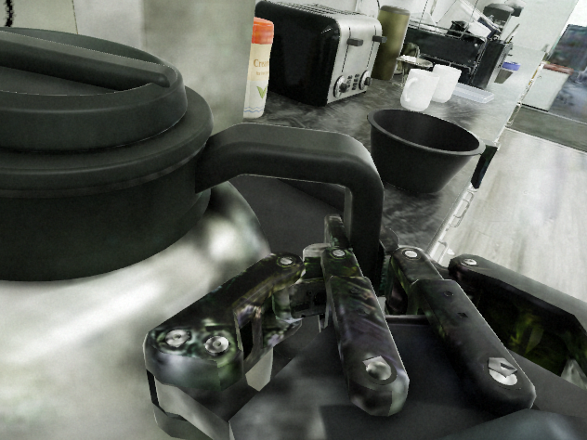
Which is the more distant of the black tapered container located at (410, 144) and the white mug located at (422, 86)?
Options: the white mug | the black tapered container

the white mug

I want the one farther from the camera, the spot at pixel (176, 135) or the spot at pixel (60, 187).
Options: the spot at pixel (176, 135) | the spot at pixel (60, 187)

the spot at pixel (176, 135)

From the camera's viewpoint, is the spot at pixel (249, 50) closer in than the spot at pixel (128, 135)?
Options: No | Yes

No

